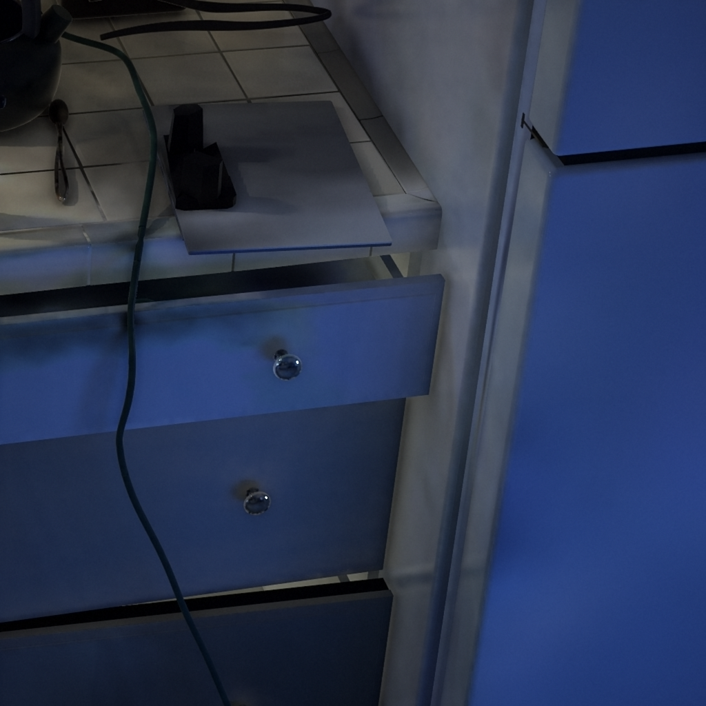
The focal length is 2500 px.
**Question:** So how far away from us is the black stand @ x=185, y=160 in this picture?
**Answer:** Approximately 8.5 ft.

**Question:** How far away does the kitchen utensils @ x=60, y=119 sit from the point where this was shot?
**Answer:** Approximately 9.0 ft.

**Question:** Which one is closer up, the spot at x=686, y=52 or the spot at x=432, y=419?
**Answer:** The spot at x=686, y=52.

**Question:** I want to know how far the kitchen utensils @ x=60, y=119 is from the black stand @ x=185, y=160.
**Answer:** Approximately 0.7 ft.

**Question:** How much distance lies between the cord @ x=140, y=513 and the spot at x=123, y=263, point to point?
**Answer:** Approximately 0.9 ft.

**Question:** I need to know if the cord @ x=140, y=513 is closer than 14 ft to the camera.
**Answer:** Yep.

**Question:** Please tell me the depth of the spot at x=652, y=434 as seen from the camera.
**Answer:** Approximately 8.7 ft.

